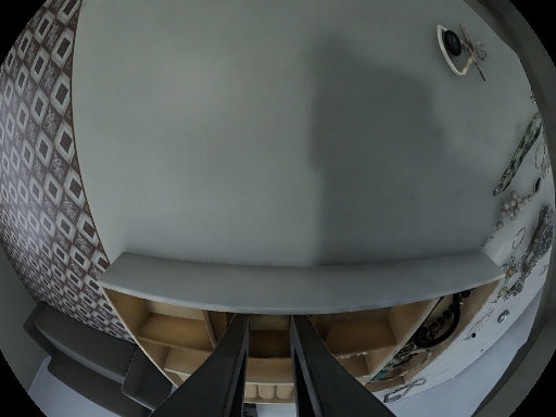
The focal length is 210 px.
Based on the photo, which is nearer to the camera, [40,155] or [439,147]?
[439,147]

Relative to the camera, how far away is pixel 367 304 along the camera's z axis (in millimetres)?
67

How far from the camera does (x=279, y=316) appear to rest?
0.299ft

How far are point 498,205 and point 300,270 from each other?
12.3 cm

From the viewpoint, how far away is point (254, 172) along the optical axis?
70 millimetres

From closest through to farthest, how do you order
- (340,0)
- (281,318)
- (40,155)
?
(340,0)
(281,318)
(40,155)

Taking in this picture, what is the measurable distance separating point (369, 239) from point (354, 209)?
0.017m

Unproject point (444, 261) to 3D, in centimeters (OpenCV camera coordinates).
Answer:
(8.7, 2.8, 8.6)

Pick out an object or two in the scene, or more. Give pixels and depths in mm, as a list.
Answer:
- black bead bracelet [425,330]: 109 mm
- long metallic jewelry [505,184]: 68 mm
- beaded chain [506,204]: 72 mm

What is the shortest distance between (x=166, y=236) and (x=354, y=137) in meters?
0.082

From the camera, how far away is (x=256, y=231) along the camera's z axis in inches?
3.18

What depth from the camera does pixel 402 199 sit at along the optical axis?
7.5cm

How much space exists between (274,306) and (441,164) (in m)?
0.085

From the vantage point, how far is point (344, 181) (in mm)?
72

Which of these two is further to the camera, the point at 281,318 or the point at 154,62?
the point at 281,318

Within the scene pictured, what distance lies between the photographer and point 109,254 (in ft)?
0.287

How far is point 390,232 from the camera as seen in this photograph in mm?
82

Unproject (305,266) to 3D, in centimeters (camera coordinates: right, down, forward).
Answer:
(1.2, 2.5, 8.8)
